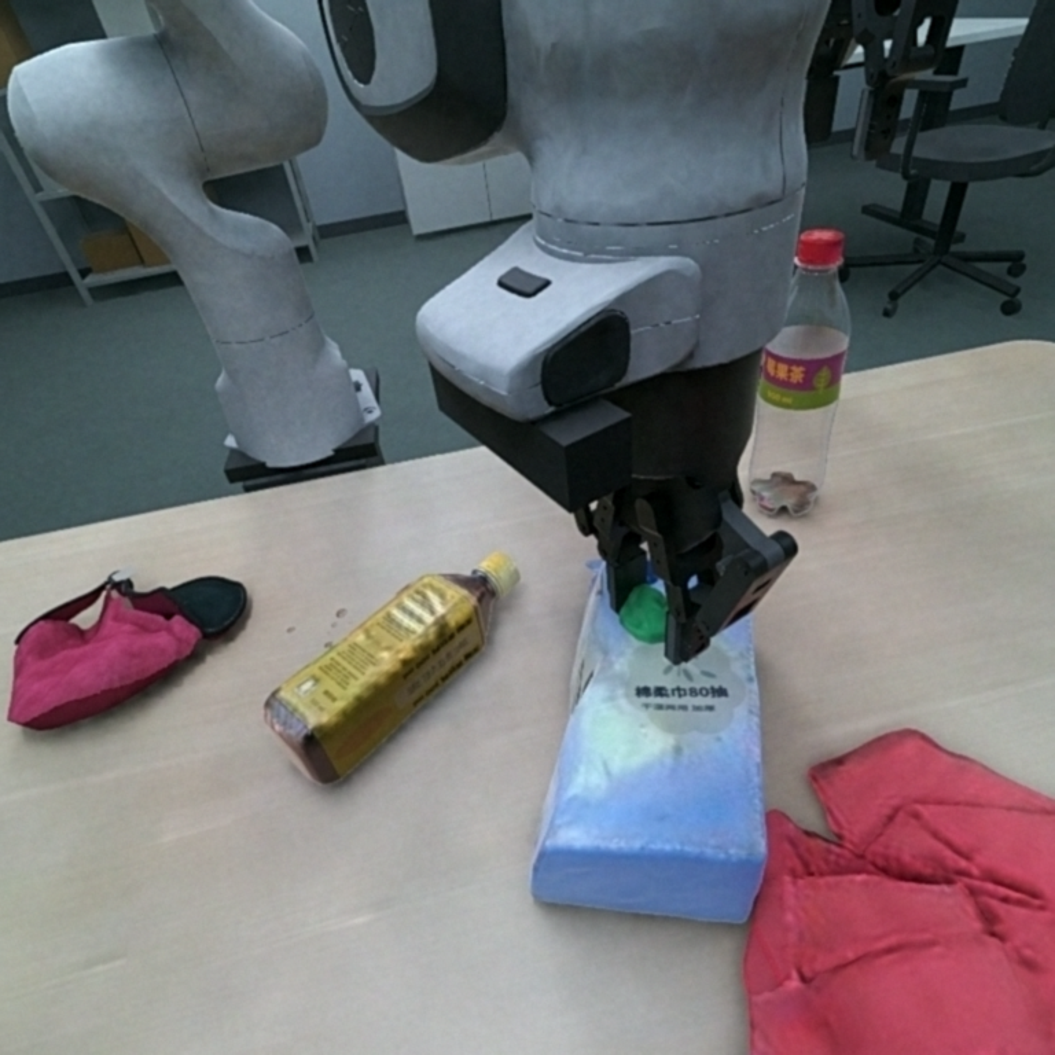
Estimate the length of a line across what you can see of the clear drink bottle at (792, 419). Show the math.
Real size ~ 20.4 cm
Edge pixels: (776, 509), (821, 265)
Apparent size = sqrt((821 - 776)**2 + (509 - 265)**2) = 248 px
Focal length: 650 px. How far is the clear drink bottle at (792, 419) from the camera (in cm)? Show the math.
Distance = focal length * real size / apparent size = 650 * 20.4 / 248 = 53.5 cm
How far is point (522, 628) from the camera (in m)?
0.52
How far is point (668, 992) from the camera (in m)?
0.33
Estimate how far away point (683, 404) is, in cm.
22.6
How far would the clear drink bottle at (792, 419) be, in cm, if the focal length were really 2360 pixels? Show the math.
Distance = focal length * real size / apparent size = 2360 * 20.4 / 248 = 194.1 cm
